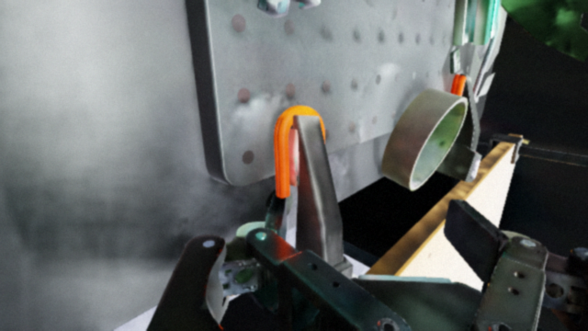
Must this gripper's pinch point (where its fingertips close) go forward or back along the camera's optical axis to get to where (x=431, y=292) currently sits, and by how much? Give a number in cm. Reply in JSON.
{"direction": "back", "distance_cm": 8.1}

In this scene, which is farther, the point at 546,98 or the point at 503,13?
the point at 546,98

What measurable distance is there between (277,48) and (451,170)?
0.252 metres

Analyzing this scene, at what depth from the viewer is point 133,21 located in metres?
0.091

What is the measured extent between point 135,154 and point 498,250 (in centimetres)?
14.4

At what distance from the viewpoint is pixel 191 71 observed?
0.355 ft

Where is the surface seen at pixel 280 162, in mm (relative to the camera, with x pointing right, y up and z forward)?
(-6, 1, 126)

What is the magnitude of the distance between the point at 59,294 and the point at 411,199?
1058 mm

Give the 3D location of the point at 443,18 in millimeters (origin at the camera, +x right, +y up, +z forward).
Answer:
(117, 114, 226)

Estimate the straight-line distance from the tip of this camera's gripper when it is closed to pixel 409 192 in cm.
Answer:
93.6

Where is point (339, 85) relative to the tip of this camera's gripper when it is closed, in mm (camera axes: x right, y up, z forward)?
(-15, 64, -14)

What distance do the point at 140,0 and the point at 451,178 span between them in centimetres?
98.4

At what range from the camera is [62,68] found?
0.082m

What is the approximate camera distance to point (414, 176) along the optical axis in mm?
255

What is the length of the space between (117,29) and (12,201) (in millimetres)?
58

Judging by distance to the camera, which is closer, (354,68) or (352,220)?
(354,68)

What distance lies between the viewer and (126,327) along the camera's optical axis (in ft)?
3.317

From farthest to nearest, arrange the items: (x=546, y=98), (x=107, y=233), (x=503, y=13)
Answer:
(x=546, y=98) → (x=503, y=13) → (x=107, y=233)

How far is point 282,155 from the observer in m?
0.125

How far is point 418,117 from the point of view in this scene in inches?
7.85

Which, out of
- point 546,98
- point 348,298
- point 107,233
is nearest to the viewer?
point 348,298

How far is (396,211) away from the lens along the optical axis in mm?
1091

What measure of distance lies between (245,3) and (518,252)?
5.18 inches

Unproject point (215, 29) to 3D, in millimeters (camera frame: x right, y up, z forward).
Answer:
(-27, 46, 98)

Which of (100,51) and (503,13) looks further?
(503,13)

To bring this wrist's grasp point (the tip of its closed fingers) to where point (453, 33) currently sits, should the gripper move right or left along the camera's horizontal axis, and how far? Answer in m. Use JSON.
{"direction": "right", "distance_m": 0.097}

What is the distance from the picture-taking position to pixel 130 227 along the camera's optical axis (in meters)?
0.106
